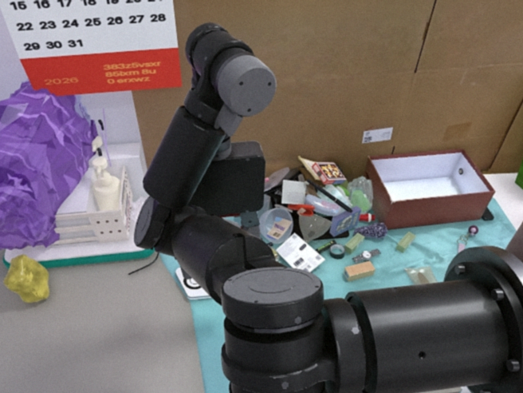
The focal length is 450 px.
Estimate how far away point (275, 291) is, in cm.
39.7
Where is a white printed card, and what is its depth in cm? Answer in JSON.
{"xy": [295, 256], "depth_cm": 109.6}
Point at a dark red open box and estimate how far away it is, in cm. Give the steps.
Position in the image: (417, 193)
Endpoints: (426, 151), (433, 224)
Span in pixels = √((433 - 426)² + (224 - 151)²) = 73 px
Physical span ≈ 20.9 cm
Distance from the camera = focal length · physical span / span in pixels = 450 · 20.9 / 73 = 128.8 cm
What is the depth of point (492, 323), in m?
0.411
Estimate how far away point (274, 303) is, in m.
0.373
